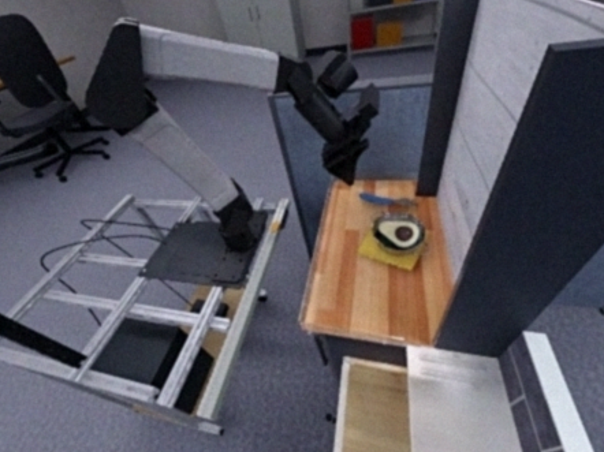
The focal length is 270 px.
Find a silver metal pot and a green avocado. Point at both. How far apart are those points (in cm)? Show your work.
Silver metal pot: at (391, 251), depth ≈ 51.3 cm
Green avocado: at (406, 239), depth ≈ 50.9 cm
Offset in the image plane ≈ 3.6 cm
Depth offset = 51.3 − 50.9 = 0.4 cm
Straight-line distance = √(offset in the image plane² + depth offset²) = √(3.6² + 0.4²) = 3.6 cm
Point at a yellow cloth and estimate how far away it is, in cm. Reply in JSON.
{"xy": [369, 241], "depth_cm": 56.2}
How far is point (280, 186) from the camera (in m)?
1.736
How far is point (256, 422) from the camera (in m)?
0.854
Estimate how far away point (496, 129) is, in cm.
32.4
